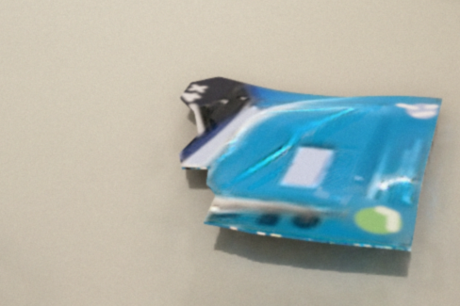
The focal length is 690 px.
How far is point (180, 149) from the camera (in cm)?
25.6
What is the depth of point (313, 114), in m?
0.241
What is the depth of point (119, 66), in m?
0.313
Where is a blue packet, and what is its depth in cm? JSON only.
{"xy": [281, 151], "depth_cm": 22.1}
